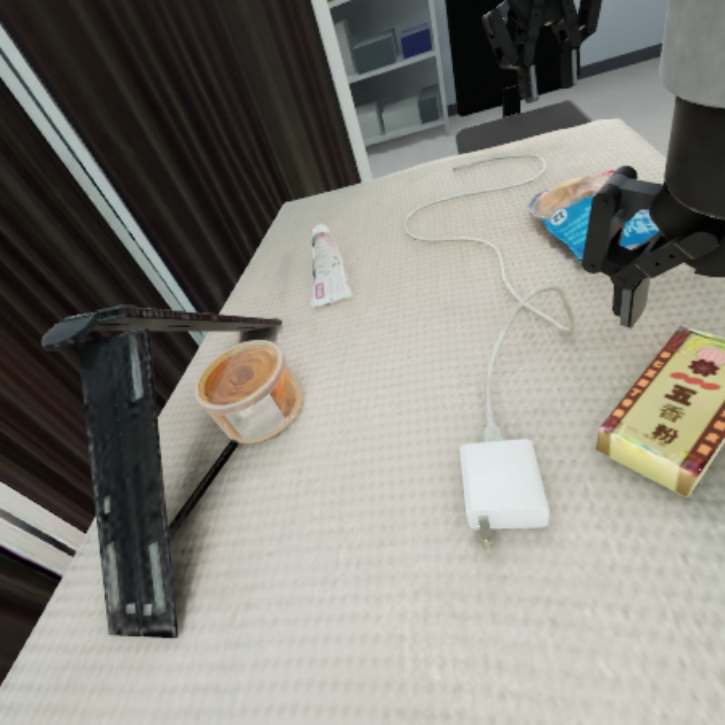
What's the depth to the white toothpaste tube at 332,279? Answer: around 0.547 m
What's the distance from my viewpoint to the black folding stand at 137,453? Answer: around 0.292 m
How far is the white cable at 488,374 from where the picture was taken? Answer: around 0.327 m
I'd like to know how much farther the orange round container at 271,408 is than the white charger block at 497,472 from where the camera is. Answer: around 0.098 m
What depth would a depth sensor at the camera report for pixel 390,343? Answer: around 0.443 m
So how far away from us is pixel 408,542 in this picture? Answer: around 0.289 m
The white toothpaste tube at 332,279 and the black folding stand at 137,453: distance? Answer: around 0.331 m
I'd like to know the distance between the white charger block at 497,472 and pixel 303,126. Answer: around 1.070 m
